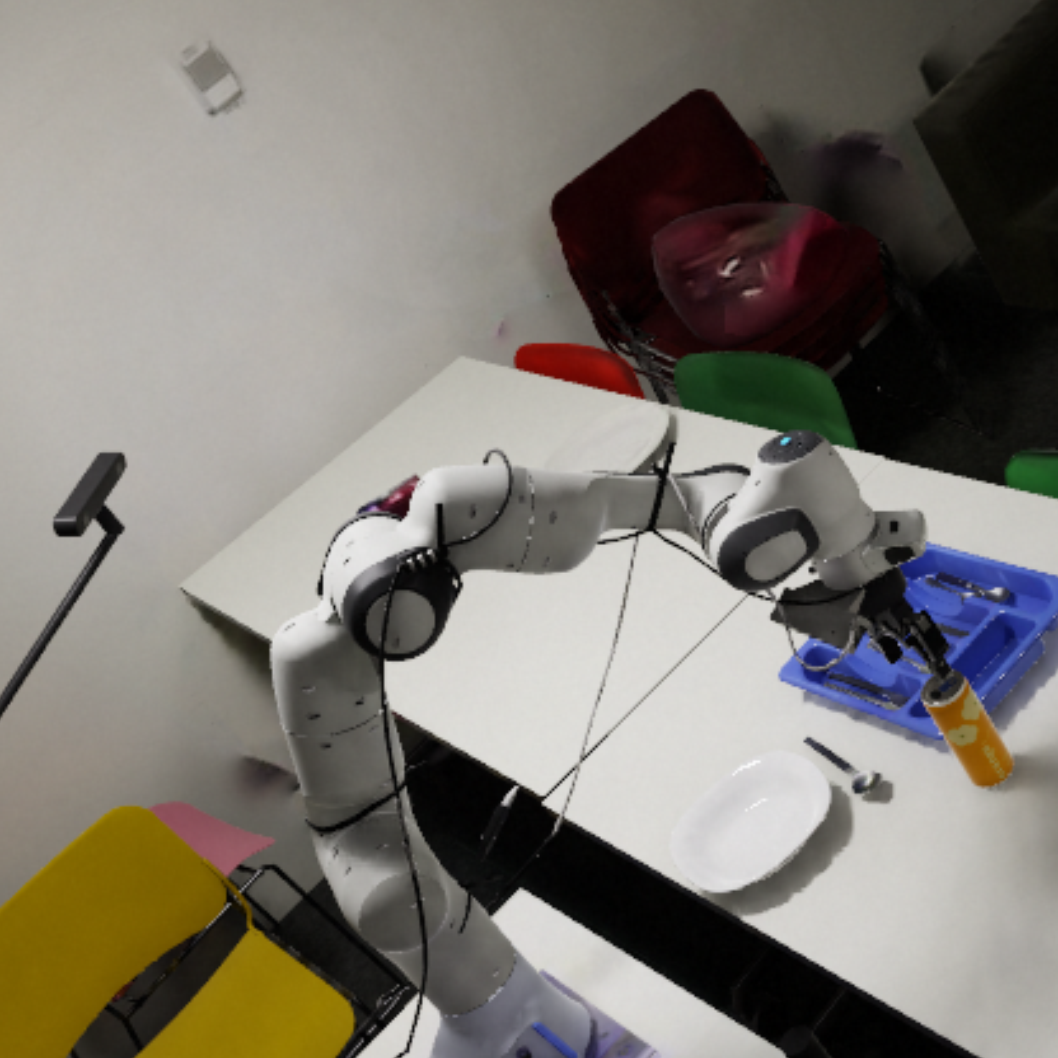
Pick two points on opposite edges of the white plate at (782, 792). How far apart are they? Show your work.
Actual size ≈ 21.3 cm
Edge pixels: (690, 882), (811, 761)
Size in the image = √((811 − 690)² + (882 − 761)²) = 171 px
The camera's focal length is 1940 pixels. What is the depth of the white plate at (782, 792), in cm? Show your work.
Distance = focal length × actual size ÷ size in the image = 1940 × 21.3 ÷ 171 = 241.6 cm
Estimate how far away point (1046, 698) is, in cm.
238.1
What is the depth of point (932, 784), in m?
2.36
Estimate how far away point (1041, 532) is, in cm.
264.3
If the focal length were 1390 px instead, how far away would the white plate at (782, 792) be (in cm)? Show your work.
Distance = focal length × actual size ÷ size in the image = 1390 × 21.3 ÷ 171 = 173.1 cm
